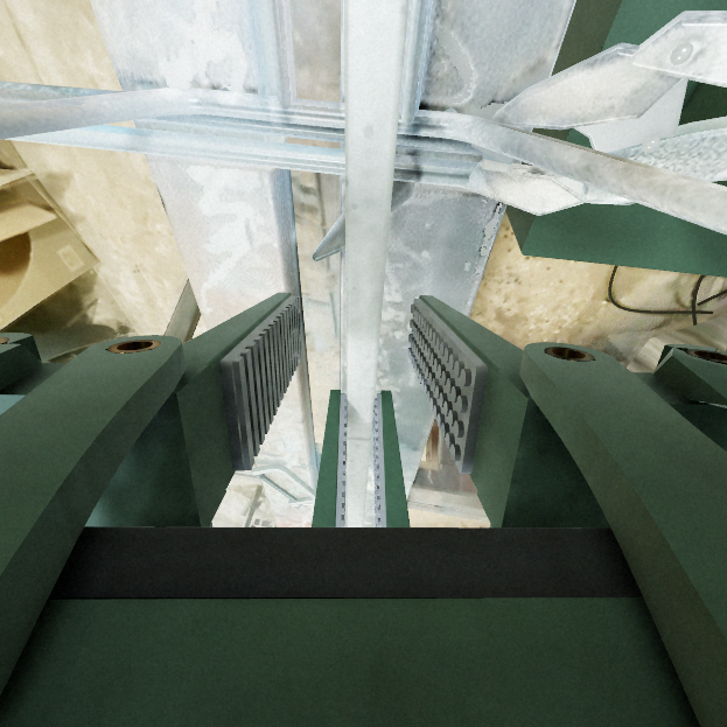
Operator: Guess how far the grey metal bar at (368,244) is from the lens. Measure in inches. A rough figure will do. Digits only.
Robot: 4
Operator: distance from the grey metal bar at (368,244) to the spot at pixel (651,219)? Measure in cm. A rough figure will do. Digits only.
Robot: 89
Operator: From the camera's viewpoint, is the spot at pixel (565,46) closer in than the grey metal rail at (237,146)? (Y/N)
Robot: N.
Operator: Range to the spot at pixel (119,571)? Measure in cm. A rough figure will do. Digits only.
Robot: 2
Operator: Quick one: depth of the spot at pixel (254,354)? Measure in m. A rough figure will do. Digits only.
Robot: 0.07
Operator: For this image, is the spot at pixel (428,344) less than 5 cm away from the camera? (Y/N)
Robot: N.
